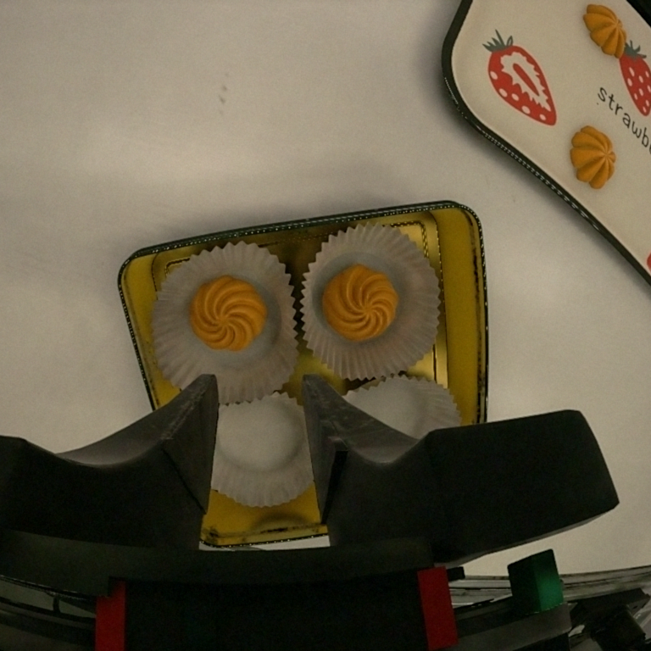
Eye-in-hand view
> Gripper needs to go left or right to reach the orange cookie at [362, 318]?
right
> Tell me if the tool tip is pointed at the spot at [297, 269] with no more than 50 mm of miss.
yep
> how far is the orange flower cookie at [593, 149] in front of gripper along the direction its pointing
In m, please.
0.118 m
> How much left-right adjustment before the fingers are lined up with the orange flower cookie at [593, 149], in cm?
right 21.9 cm
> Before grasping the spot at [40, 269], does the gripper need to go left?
yep
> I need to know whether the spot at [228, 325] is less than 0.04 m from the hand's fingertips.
nope
